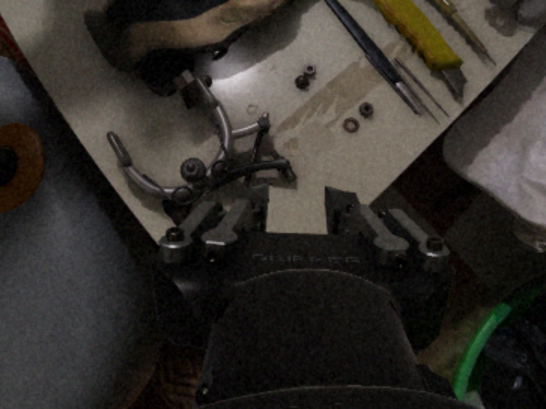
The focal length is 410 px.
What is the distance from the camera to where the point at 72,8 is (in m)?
0.353

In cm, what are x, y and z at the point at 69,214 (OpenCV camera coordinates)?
(-19.5, 1.1, 36.7)

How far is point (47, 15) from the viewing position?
0.352 metres

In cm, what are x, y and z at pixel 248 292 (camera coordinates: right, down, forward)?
(-0.5, 1.9, 9.0)

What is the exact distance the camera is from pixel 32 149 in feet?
1.200

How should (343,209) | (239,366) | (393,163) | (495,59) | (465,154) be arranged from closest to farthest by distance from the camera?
(239,366)
(343,209)
(393,163)
(495,59)
(465,154)

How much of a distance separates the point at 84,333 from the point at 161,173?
0.557 ft

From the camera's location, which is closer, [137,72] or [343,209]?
[343,209]

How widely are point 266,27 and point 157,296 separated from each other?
291 mm

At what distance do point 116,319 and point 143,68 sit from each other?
9.10 inches

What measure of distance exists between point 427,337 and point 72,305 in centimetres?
33.0

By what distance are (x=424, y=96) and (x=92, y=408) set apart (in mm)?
424

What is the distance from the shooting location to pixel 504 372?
0.503m

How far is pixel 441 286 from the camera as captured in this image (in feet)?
0.365

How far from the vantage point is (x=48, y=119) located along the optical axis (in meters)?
0.404

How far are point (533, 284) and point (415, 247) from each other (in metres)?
0.521

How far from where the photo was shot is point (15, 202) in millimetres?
355

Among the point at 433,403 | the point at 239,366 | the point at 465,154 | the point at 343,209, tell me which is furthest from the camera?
the point at 465,154

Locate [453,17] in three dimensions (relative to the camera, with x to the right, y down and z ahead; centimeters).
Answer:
(16.9, -17.6, 33.7)

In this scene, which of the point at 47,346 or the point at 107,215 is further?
the point at 107,215

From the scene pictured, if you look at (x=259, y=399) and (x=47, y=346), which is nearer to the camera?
(x=259, y=399)

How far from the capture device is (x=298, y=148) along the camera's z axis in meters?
0.321

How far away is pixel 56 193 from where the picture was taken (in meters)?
0.368
